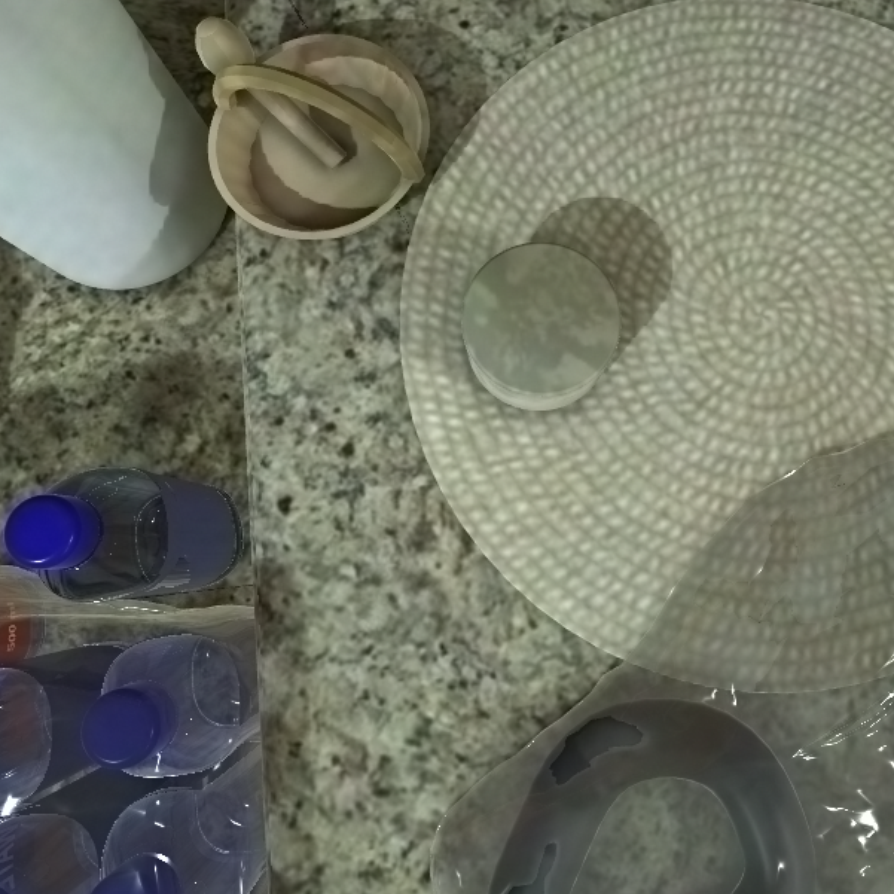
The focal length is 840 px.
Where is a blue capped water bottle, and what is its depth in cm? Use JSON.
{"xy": [206, 539], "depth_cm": 44.5}
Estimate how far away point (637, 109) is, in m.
0.449
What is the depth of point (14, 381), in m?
0.530
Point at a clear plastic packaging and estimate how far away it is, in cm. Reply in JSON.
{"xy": [824, 798], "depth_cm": 35.8}
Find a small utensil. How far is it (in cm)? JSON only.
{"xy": [313, 140], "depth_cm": 42.0}
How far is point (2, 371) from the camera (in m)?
0.531
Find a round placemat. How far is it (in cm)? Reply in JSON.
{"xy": [793, 188], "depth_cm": 44.4}
